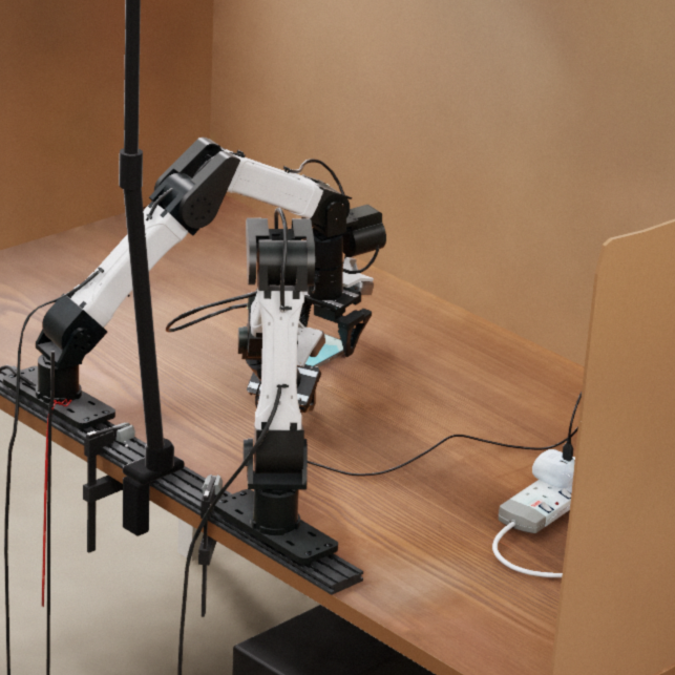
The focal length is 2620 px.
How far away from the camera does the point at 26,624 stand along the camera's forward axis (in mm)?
4839

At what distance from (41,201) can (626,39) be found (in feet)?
3.75

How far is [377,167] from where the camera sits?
14.694 feet

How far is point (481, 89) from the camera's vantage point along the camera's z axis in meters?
4.24

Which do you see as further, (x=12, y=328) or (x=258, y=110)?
(x=258, y=110)

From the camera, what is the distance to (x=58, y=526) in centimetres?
516.5

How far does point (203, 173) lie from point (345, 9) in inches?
24.40

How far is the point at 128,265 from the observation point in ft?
12.92

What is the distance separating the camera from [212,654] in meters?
4.77

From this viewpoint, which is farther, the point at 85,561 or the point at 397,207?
the point at 85,561

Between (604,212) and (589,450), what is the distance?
1029 millimetres

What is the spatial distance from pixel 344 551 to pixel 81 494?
1.69m

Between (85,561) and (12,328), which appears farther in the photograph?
(85,561)

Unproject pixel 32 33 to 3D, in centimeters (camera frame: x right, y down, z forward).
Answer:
(-51.5, -51.3, 442.1)

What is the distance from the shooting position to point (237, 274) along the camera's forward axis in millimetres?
4498

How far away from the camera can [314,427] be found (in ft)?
13.14

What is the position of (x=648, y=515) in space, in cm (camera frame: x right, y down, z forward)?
(39.1, 22.4, 328.2)
